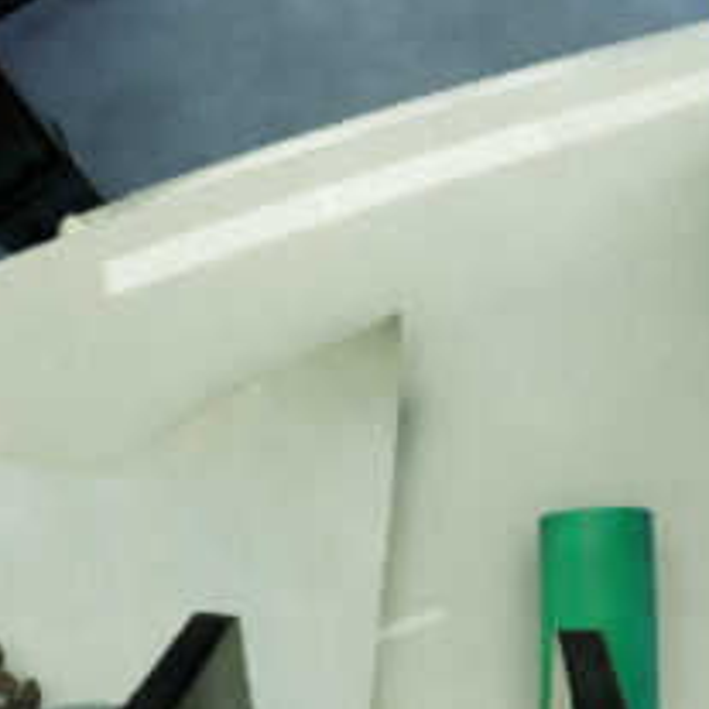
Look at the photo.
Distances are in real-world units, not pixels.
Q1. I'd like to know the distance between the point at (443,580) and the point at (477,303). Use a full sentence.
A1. The distance from the point at (443,580) to the point at (477,303) is 0.079 meters.

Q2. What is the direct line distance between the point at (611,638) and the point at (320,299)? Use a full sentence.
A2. The actual distance between the point at (611,638) and the point at (320,299) is close to 0.121 meters.

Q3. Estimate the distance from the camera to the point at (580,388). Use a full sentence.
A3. The point at (580,388) sits 0.192 meters from the camera.

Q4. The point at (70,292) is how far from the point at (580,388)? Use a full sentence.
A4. In the real scene, the point at (580,388) and the point at (70,292) are separated by 0.158 meters, point to point.

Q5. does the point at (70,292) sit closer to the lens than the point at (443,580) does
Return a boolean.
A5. False

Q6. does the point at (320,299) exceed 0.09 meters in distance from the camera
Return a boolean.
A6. True

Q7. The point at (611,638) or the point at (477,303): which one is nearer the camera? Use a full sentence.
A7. Between the point at (611,638) and the point at (477,303), the one more in the foreground is the point at (611,638).

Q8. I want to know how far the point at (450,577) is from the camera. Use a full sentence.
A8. Looking through the camera, the point at (450,577) is about 0.182 meters away.

